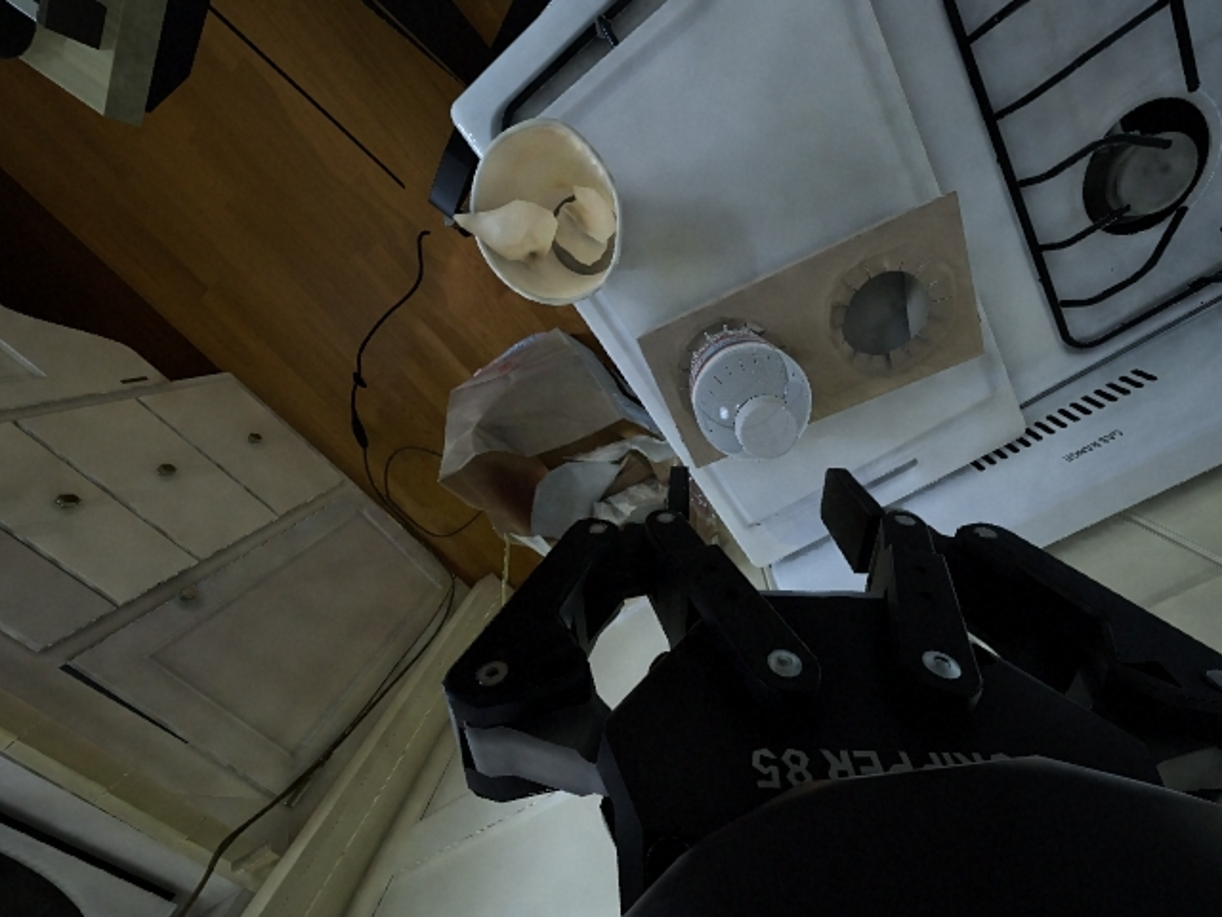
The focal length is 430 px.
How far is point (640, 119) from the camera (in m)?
0.317
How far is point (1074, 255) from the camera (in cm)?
40.5
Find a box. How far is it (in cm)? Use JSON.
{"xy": [856, 329], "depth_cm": 36.5}
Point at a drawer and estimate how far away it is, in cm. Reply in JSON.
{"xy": [270, 480], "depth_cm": 126.9}
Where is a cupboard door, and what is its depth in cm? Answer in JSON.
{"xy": [316, 667], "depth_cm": 109.8}
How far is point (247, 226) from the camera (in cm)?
123.0
